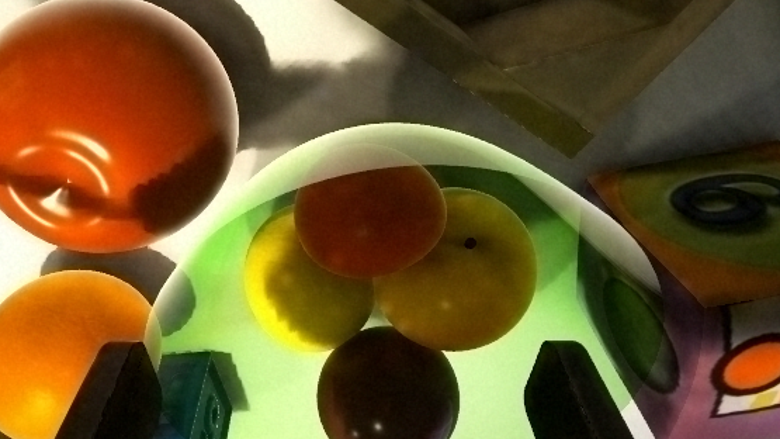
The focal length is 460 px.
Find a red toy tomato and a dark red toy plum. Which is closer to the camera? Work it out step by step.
Red toy tomato: at (94, 134), depth ≈ 11.1 cm
Dark red toy plum: at (385, 398), depth ≈ 15.7 cm
Comparison: 11.1 < 15.7
Answer: red toy tomato
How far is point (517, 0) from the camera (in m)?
0.15
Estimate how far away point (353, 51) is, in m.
0.17
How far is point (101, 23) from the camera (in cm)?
11.7
